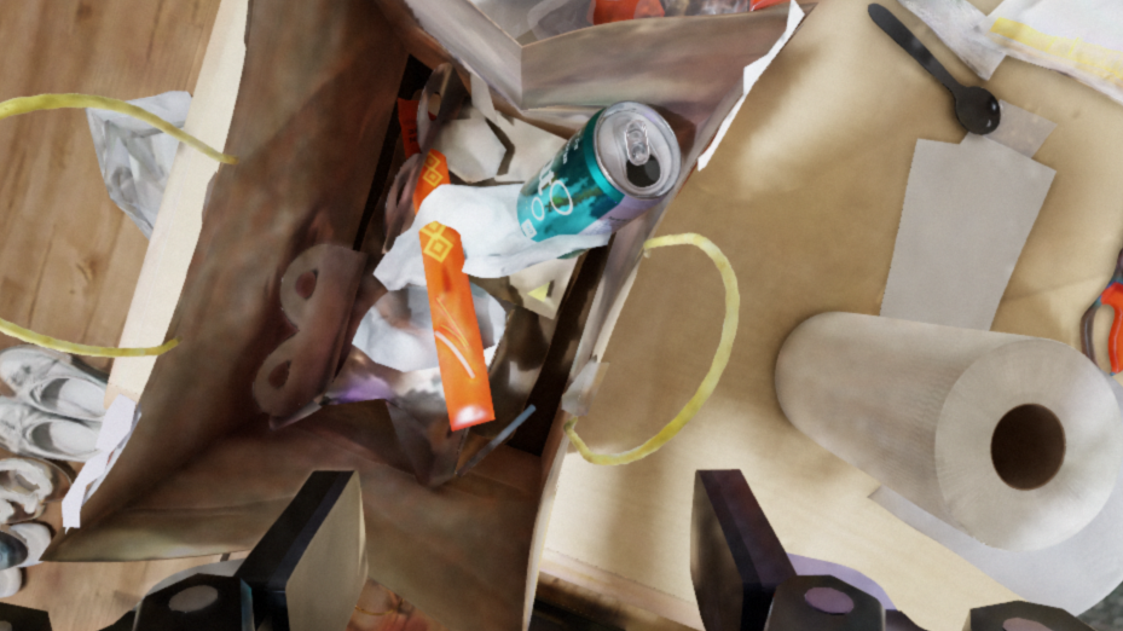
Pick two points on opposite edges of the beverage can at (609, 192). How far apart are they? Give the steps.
True size: about 5.7 cm
Endpoints: (562, 145), (636, 218)
Size in the image = sqrt((636 - 562)^2 + (218 - 145)^2) = 104 px
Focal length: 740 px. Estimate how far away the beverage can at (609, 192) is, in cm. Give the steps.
Depth = focal length * true size / size in the image = 740 * 5.7 / 104 = 40.6 cm
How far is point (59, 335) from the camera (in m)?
1.41
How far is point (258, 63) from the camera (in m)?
0.28
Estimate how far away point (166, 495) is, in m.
0.37
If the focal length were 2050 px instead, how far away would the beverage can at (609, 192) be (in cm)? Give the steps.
Depth = focal length * true size / size in the image = 2050 * 5.7 / 104 = 112.4 cm
